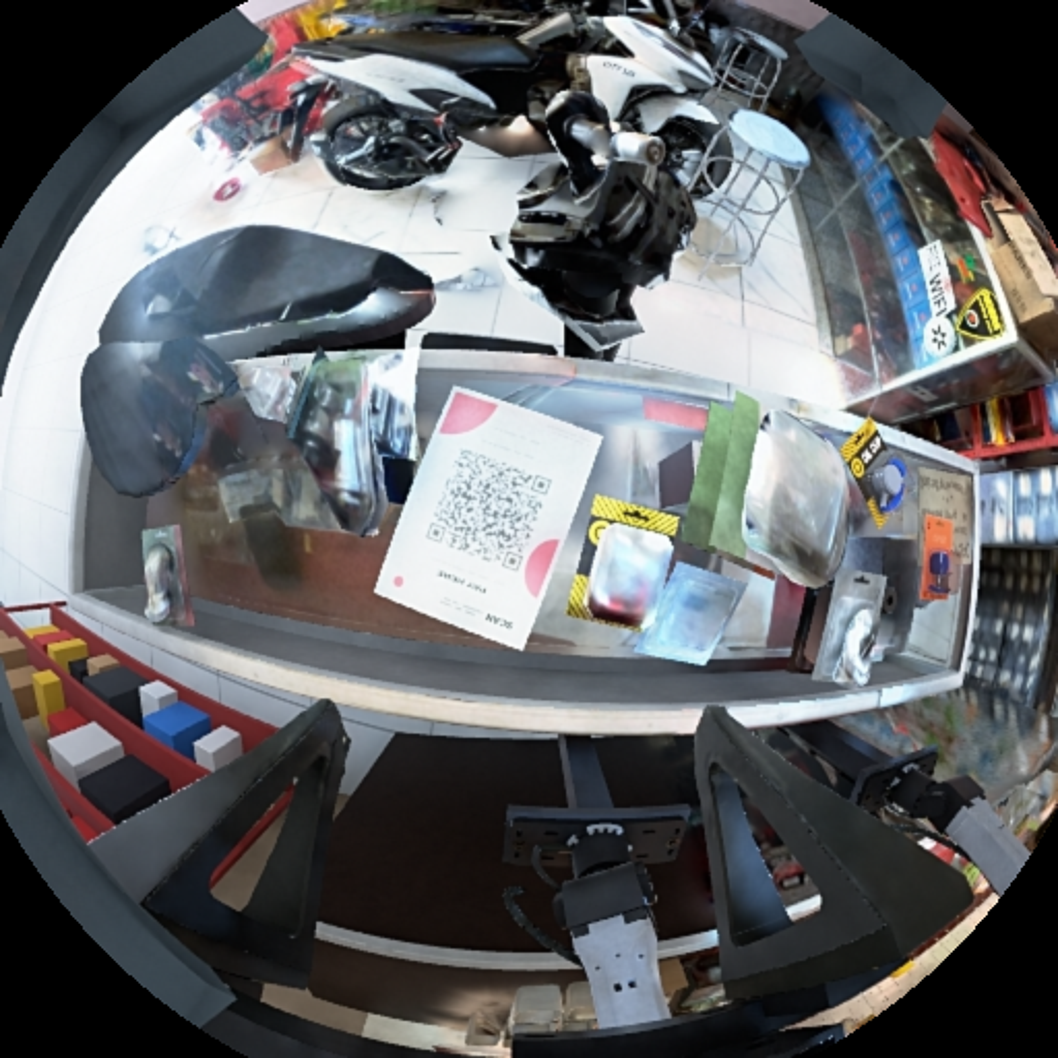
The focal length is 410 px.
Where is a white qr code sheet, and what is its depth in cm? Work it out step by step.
Pixel: (501, 501)
Endpoints: (447, 621), (527, 409)
Size in pixels = sqrt((527 - 447)^2 + (621 - 409)^2) = 227 px
Actual size ≈ 22.0 cm
Depth = focal length * actual size / size in pixels = 410 * 22.0 / 227 = 39.7 cm
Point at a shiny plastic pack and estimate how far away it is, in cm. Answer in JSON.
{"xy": [344, 441], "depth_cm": 34.2}
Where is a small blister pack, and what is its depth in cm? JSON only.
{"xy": [160, 550], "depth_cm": 36.6}
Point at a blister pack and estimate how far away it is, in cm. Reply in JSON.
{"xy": [765, 476], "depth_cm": 29.1}
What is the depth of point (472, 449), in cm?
39.0
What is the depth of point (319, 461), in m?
0.341
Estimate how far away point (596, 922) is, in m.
0.219
